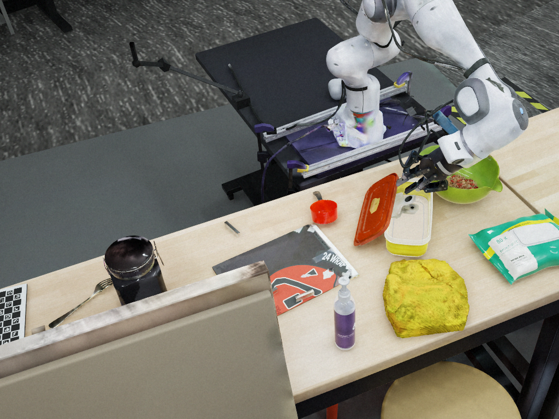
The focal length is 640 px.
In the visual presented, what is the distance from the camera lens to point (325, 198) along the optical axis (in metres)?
1.789

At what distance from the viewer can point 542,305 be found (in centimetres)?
150.4

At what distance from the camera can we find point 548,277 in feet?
4.991

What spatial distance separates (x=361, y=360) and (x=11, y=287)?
89.7cm

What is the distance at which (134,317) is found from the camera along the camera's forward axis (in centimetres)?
106.1

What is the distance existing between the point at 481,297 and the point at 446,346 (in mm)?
141

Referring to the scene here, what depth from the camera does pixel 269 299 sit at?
3.617 ft

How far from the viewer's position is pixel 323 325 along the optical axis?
1.470 m

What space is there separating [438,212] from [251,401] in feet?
2.595

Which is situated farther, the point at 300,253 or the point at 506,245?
the point at 300,253

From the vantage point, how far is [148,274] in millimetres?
1450

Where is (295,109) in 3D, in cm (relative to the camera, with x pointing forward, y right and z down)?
(245.9, 6.2, -38.4)

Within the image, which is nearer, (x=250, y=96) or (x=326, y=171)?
(x=326, y=171)

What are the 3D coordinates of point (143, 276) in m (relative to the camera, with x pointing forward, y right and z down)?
(1.446, -0.306, 0.151)

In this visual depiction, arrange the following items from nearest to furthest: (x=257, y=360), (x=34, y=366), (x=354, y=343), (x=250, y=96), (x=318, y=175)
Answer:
(x=34, y=366) → (x=257, y=360) → (x=354, y=343) → (x=318, y=175) → (x=250, y=96)

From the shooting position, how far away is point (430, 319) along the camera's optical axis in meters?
1.417

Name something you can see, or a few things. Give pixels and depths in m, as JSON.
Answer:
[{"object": "yellow cloth", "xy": [427, 287], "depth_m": 1.478}, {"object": "black jar", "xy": [133, 283], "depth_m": 1.438}, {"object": "utensil", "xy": [51, 325], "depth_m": 1.528}, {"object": "red lunchbox lid", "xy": [372, 226], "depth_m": 1.618}, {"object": "red cup", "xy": [320, 209], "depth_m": 1.744}]

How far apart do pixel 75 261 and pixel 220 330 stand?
7.133 ft
